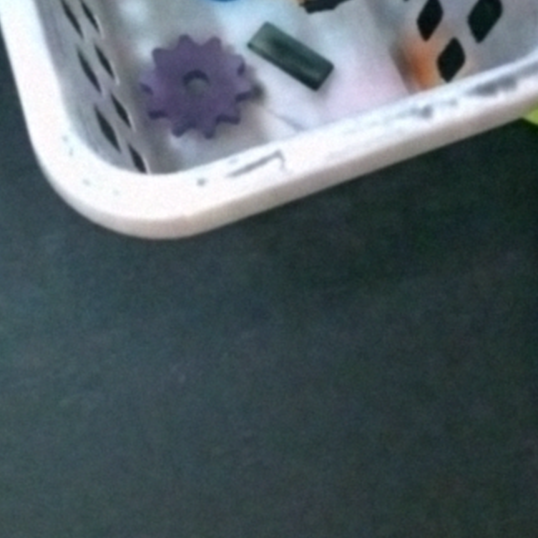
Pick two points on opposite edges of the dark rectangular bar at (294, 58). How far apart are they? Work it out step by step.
Actual size ~ 4.3 cm
Edge pixels: (255, 33), (325, 78)
Apparent size = sqrt((325 - 255)**2 + (78 - 33)**2) = 83 px
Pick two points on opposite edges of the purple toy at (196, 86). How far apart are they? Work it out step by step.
Actual size ~ 5.4 cm
Edge pixels: (139, 83), (252, 90)
Apparent size = sqrt((252 - 139)**2 + (90 - 83)**2) = 113 px
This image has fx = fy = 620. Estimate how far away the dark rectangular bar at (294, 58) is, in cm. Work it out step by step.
Distance from the camera = focal length * actual size / apparent size = 620 * 4.3 / 83 = 32.1 cm
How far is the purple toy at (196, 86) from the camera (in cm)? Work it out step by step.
Distance from the camera = focal length * actual size / apparent size = 620 * 5.4 / 113 = 29.6 cm
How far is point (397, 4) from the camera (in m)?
0.330
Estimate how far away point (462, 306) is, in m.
0.305
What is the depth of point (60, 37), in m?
0.205
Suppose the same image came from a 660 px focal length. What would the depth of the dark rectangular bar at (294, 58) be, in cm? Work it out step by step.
Distance from the camera = focal length * actual size / apparent size = 660 * 4.3 / 83 = 34.2 cm
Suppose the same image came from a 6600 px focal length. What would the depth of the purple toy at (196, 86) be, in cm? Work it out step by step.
Distance from the camera = focal length * actual size / apparent size = 6600 * 5.4 / 113 = 315.4 cm
